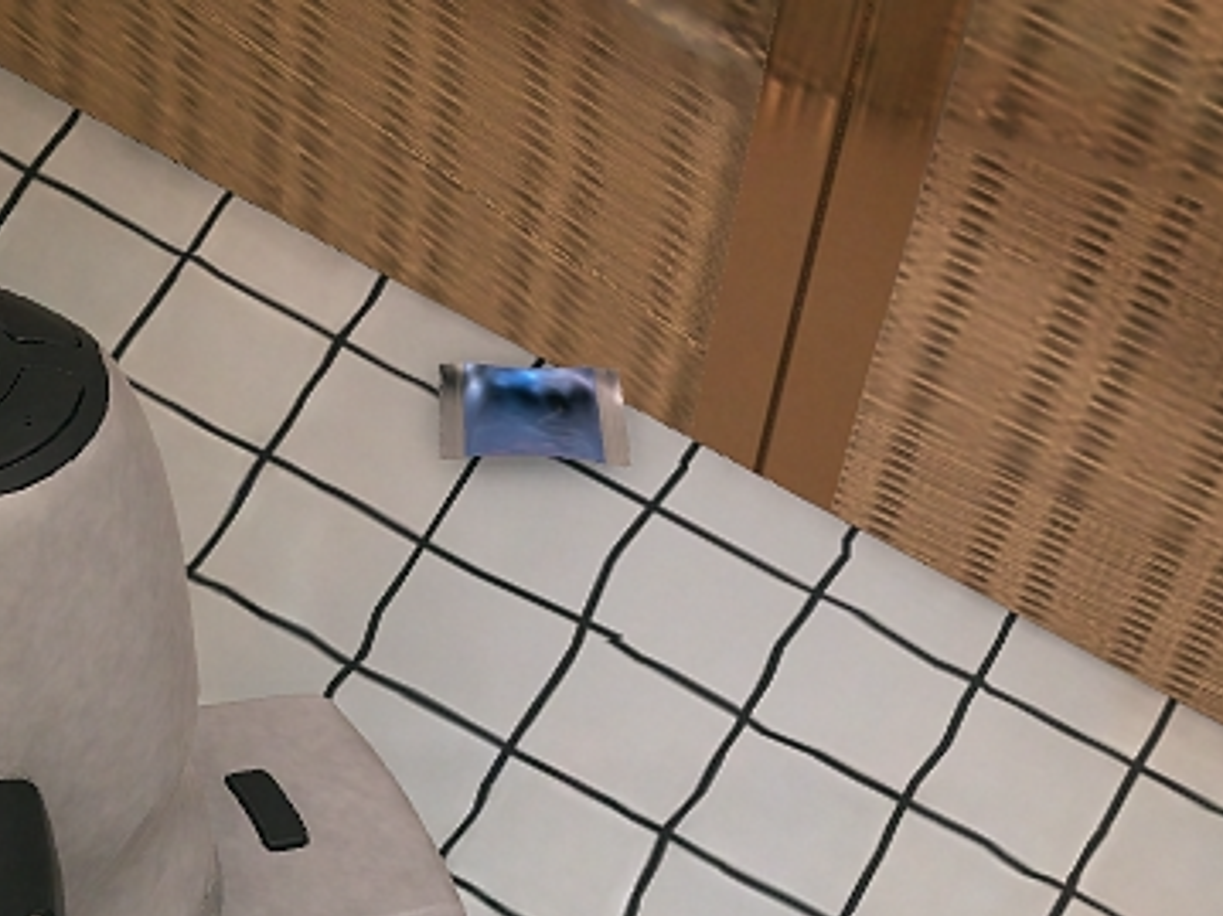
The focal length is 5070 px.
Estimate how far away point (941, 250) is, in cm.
169.8
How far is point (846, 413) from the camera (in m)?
1.836
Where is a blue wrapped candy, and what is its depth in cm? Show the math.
Location: (499, 396)
Endpoints: (440, 409), (623, 417)
Span in the image = √((623 - 440)² + (417 - 409)²) = 183 px
Real span ≈ 4.8 cm
Distance = focal length × real span / span in the image = 5070 × 4.8 / 183 = 133.0 cm
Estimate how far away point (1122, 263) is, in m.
1.651
